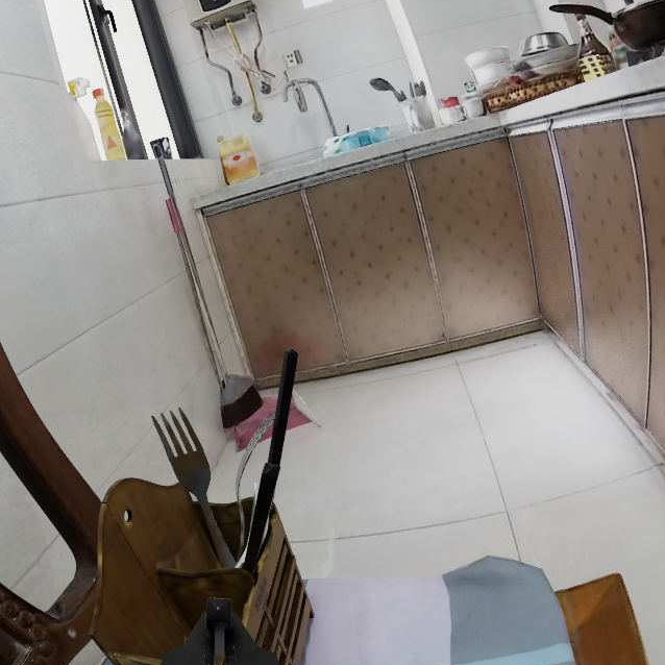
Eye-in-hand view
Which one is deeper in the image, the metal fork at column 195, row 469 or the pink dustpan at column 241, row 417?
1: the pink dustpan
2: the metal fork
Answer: 1: the pink dustpan
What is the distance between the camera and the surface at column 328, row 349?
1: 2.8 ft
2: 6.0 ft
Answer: 2: 6.0 ft
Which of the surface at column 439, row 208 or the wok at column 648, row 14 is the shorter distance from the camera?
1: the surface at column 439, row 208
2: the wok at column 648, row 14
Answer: 2: the wok at column 648, row 14
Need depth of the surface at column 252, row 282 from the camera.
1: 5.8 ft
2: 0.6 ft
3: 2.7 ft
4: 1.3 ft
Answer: 1: 5.8 ft
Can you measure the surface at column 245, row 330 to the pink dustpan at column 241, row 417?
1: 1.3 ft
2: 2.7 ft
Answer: 1: 1.3 ft
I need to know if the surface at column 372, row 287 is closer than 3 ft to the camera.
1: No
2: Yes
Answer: 1: No
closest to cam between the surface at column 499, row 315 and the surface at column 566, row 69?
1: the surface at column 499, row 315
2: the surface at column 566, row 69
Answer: 2: the surface at column 566, row 69
